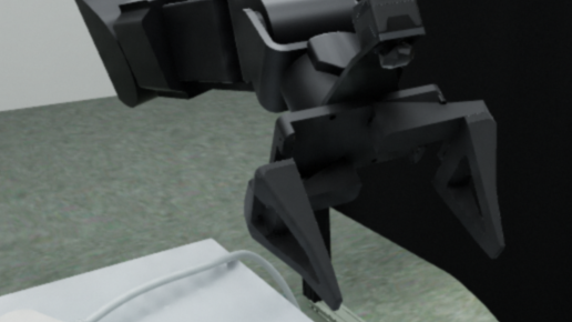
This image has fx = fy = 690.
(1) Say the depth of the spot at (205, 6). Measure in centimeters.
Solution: 53.0
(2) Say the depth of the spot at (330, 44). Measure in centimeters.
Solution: 40.6
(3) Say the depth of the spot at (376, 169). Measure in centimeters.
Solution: 161.5
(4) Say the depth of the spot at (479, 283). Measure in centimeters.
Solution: 135.8
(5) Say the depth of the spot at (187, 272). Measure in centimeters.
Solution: 52.0
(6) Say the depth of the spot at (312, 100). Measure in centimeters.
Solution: 40.4
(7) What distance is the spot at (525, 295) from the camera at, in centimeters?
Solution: 124.5
